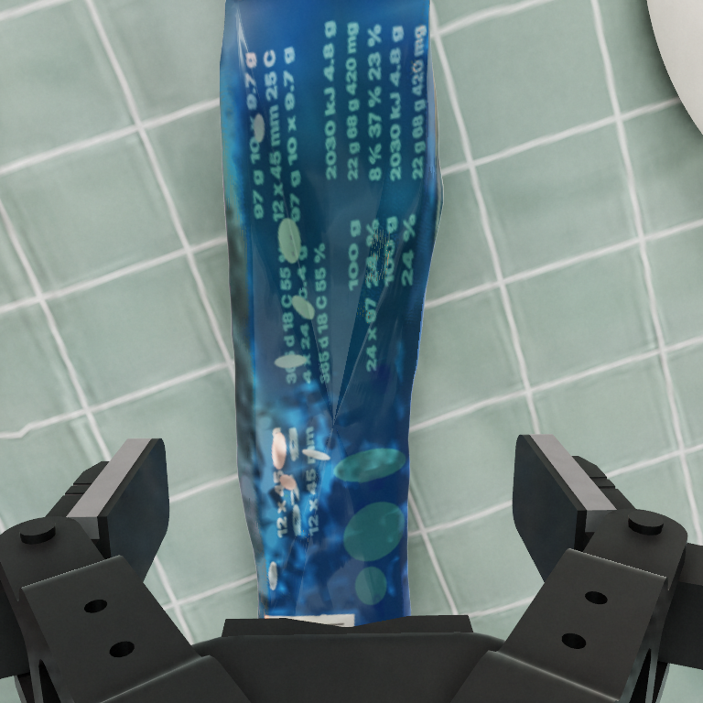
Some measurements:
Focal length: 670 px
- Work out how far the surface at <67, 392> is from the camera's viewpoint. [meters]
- 0.219m from the camera.
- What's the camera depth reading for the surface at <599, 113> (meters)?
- Looks like 0.207m.
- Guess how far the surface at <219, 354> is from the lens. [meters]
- It's 0.221m away.
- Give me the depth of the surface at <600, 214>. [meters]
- The depth is 0.215m.
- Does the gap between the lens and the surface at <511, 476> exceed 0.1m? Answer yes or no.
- yes
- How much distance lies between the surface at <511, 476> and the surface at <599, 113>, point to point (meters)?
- I'd say 0.122m.
